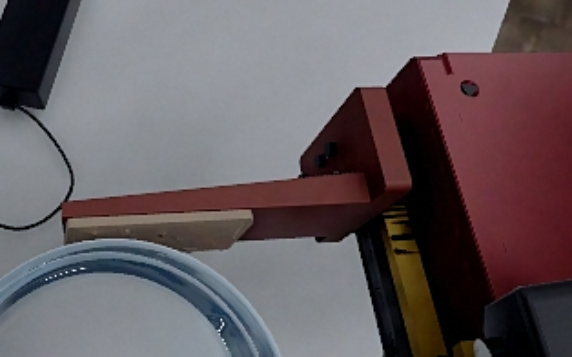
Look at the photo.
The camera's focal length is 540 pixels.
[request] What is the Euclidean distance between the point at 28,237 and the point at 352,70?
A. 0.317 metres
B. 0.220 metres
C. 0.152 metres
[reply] A. 0.317 metres
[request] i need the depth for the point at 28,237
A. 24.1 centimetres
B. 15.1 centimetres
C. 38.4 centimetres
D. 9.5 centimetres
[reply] C. 38.4 centimetres
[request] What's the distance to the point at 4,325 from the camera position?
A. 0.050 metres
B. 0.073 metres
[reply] B. 0.073 metres
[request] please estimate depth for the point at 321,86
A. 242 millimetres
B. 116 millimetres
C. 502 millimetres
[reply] C. 502 millimetres
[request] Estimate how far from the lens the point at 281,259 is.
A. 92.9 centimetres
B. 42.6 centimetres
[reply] B. 42.6 centimetres
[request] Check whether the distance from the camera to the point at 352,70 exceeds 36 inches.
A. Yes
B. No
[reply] B. No
